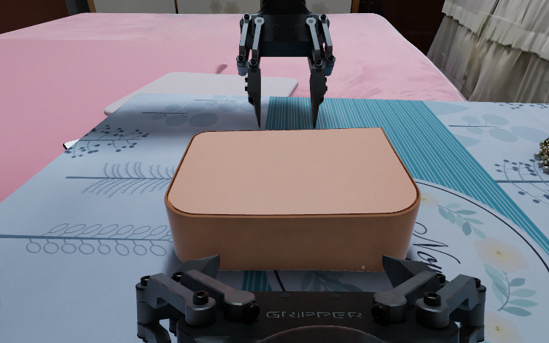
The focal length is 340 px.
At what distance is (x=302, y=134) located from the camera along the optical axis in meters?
0.312

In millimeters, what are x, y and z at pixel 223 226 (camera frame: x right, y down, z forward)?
(-33, 35, 218)

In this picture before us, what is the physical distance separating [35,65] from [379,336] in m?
1.401

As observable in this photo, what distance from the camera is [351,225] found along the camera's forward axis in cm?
21.6

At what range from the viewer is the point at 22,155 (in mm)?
630

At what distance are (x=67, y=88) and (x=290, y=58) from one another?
716 millimetres

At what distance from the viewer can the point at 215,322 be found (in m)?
0.114

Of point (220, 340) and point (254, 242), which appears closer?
point (220, 340)

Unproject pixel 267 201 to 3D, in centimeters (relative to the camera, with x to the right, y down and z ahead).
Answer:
(-0.5, 2.0, 22.7)

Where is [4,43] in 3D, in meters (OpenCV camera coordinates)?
(-1.140, -0.542, 1.439)

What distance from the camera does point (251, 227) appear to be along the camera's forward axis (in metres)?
0.217

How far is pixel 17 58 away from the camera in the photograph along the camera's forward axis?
1.223m

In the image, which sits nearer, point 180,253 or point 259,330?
point 259,330

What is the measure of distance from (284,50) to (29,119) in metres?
0.697

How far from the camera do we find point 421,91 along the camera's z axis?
91.7 cm

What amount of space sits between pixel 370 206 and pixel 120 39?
159.6 cm

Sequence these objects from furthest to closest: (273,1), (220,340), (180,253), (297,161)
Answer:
(273,1)
(297,161)
(180,253)
(220,340)

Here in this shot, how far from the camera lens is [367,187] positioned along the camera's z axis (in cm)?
23.9

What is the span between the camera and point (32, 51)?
1.317 m

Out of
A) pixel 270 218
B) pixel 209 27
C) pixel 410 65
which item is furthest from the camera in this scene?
pixel 209 27

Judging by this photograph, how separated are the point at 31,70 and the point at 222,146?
1.131 metres

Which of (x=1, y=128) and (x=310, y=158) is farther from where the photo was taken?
(x=1, y=128)

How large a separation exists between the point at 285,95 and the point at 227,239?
68.3cm
